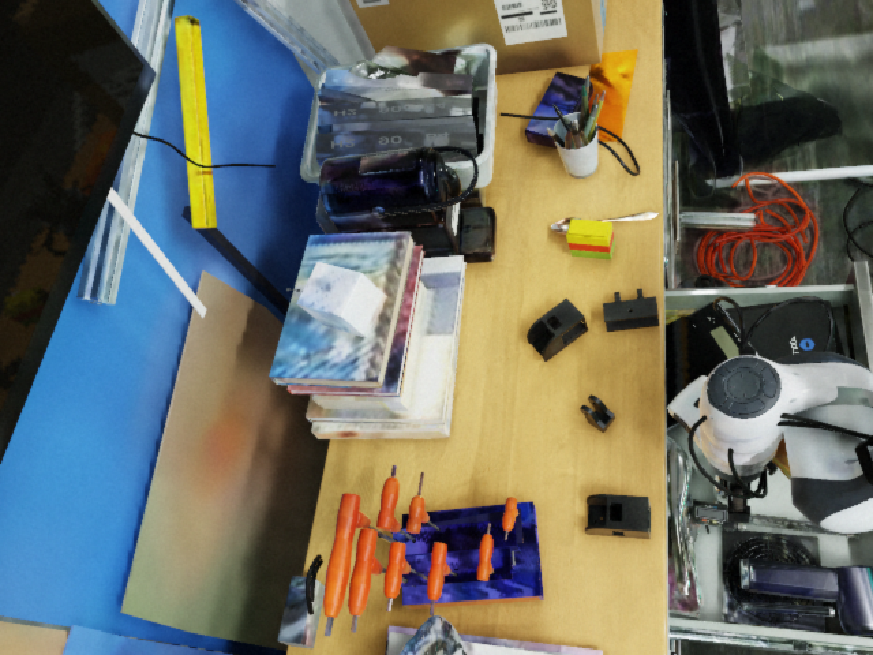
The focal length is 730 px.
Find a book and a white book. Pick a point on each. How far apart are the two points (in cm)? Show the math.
Book: at (382, 264), depth ≈ 106.4 cm
White book: at (439, 343), depth ≈ 110.1 cm
Gap in the image plane ≈ 14.3 cm
Depth gap = 110.1 - 106.4 = 3.7 cm
Straight-line distance = sqrt(gap in the image plane^2 + depth gap^2) = sqrt(14.3^2 + 3.7^2) = 14.8 cm
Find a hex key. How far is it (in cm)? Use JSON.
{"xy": [418, 505], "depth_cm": 87.4}
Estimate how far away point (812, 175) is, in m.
2.132
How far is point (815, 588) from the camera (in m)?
0.942
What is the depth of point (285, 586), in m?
1.515
